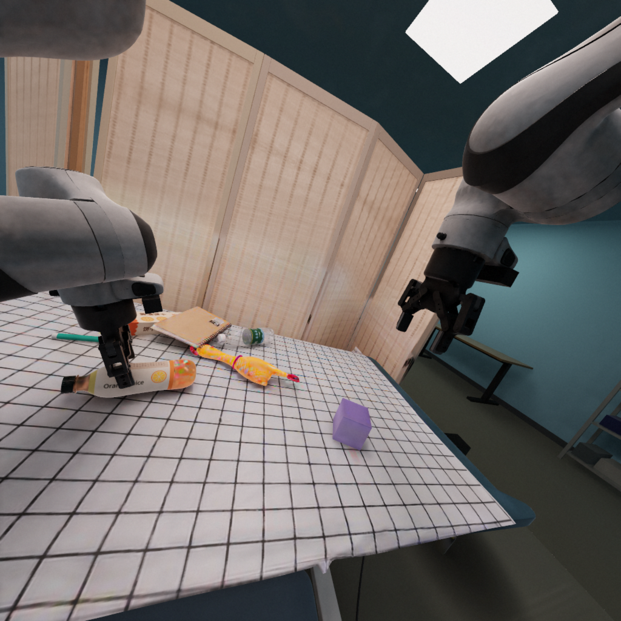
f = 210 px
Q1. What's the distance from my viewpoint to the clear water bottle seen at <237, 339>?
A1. The distance from the camera to the clear water bottle seen at <237, 339> is 719 millimeters.

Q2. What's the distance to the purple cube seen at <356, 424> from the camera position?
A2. Seen from the camera, the purple cube seen at <356, 424> lies at a depth of 486 millimeters.

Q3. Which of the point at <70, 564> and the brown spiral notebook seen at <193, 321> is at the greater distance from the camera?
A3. Looking at the point at <70, 564> and the brown spiral notebook seen at <193, 321>, the one further back is the brown spiral notebook seen at <193, 321>.

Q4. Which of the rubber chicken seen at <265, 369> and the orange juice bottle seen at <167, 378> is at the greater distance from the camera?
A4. Of the rubber chicken seen at <265, 369> and the orange juice bottle seen at <167, 378>, the one sitting further away is the rubber chicken.

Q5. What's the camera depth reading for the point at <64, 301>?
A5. In camera coordinates, the point at <64, 301> has a depth of 310 millimeters.

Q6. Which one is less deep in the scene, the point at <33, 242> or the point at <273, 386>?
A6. In this photo, of the point at <33, 242> and the point at <273, 386>, the one closer to the camera is the point at <33, 242>.

